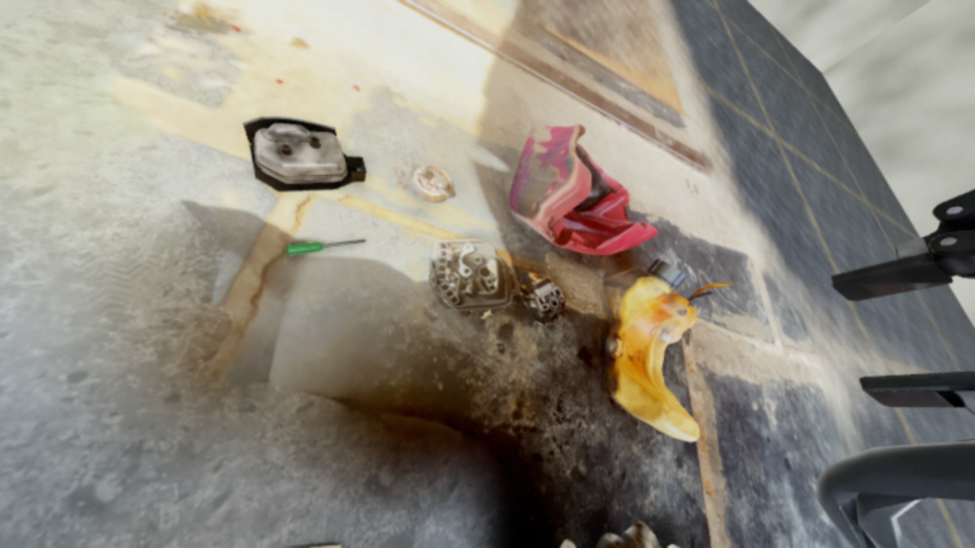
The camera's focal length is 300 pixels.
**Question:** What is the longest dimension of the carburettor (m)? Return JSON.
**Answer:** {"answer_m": 0.09}

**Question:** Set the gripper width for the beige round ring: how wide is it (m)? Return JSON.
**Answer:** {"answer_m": 0.05}

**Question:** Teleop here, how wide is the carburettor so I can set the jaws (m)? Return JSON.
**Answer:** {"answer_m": 0.06}

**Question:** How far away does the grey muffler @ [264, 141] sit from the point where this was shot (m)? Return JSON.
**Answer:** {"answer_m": 0.33}

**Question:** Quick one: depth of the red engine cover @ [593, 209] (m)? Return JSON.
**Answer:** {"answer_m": 0.55}

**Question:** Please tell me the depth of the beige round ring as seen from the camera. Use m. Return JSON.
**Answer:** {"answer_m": 0.43}

